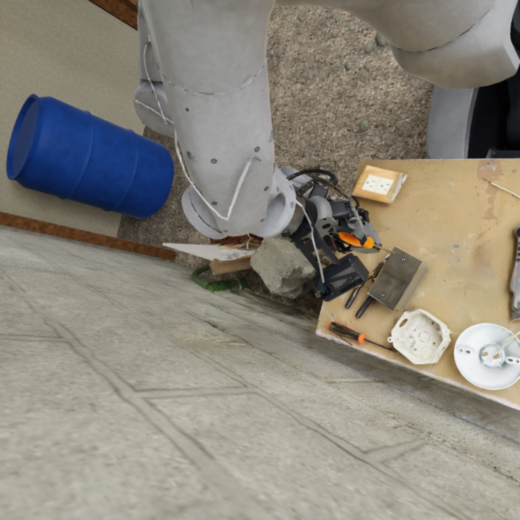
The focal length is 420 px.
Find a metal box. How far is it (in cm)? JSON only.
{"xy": [403, 302], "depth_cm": 81.4}
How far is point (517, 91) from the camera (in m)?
1.112
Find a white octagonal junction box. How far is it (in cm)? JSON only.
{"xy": [423, 348], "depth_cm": 79.1}
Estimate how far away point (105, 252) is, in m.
2.186
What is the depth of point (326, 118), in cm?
202.3
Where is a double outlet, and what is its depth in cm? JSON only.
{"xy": [385, 183], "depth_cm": 88.3}
